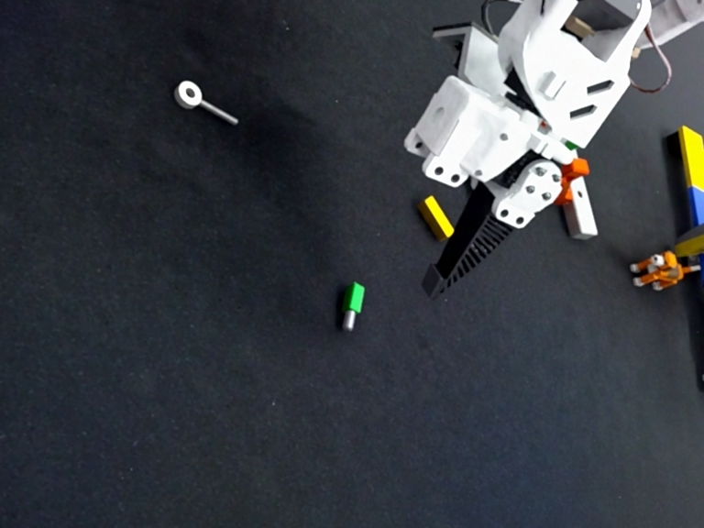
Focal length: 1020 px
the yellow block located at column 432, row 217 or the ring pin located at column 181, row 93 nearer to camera ring pin
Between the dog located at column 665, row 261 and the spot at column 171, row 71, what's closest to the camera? spot at column 171, row 71
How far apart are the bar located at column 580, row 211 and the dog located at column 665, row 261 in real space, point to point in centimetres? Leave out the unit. 7.1
